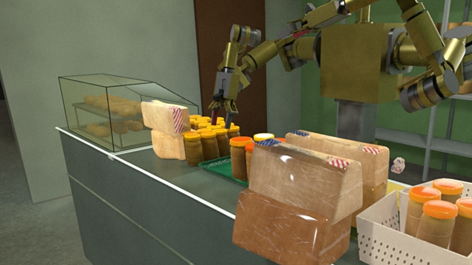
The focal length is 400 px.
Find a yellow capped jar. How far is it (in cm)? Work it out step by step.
Pixel: (194, 148)
Endpoints: (193, 140), (196, 166)
Apparent span = √((196 − 193)² + (166 − 140)²) = 26 px
Physical span ≈ 9.7 cm
Distance = focal length × physical span / apparent span = 400 × 9.7 / 26 = 149.2 cm
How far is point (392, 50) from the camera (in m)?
1.448
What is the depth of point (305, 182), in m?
0.896
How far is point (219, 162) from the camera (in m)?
1.515
